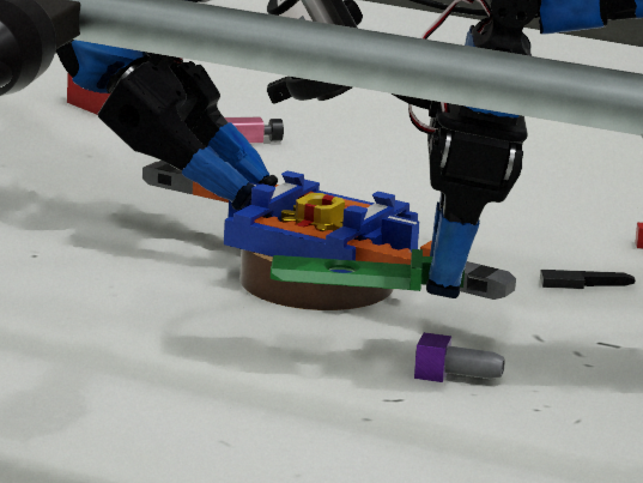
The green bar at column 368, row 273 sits 142 centimetres from the camera.
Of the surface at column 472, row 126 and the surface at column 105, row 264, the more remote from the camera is the surface at column 105, row 264.
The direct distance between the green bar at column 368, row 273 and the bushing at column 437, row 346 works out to 6 centimetres.
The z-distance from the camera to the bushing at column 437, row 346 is 143 centimetres.
